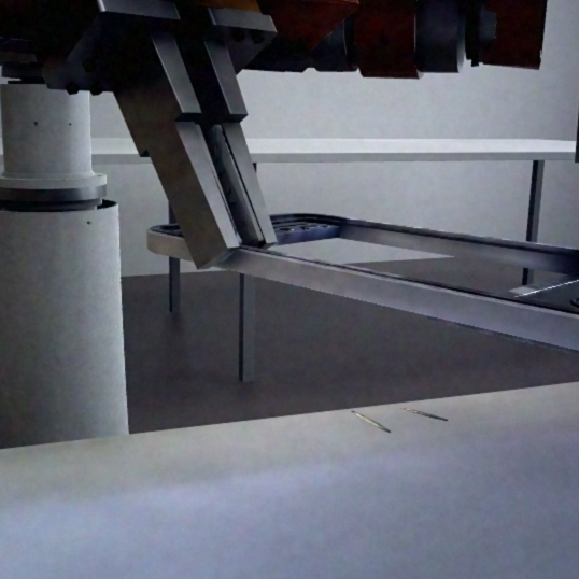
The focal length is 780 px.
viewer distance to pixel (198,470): 267mm.
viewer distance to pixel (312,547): 222mm.
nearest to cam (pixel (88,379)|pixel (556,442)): Pixel (556,442).
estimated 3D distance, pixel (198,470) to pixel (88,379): 683mm.
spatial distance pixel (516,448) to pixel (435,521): 68mm.
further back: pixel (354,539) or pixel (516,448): Pixel (516,448).
